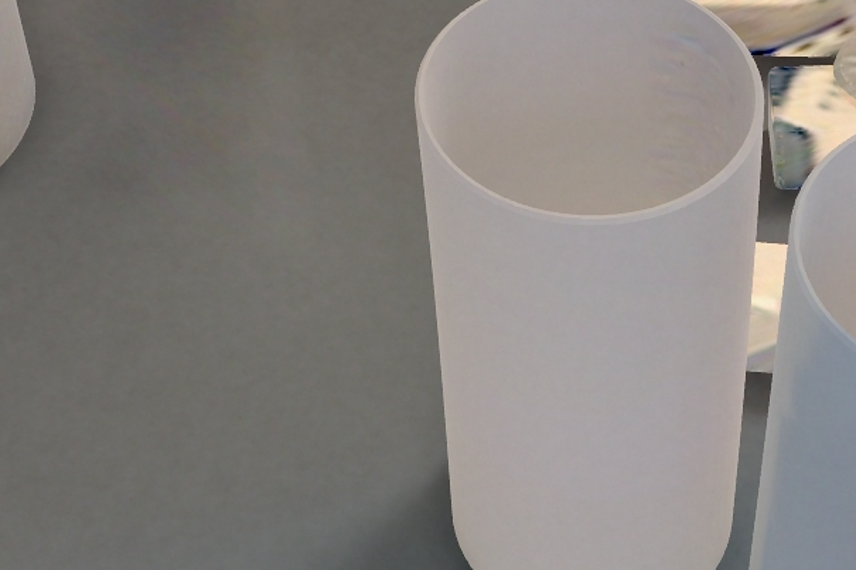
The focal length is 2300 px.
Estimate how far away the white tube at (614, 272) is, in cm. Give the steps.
True size ~ 7.8 cm
Edges: (433, 272), (753, 272)
Size in the image = 753 - 433 = 320 px
Depth = focal length * true size / size in the image = 2300 * 7.8 / 320 = 56.1 cm
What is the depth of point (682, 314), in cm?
54.4
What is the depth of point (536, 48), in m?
0.578
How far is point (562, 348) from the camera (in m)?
0.547
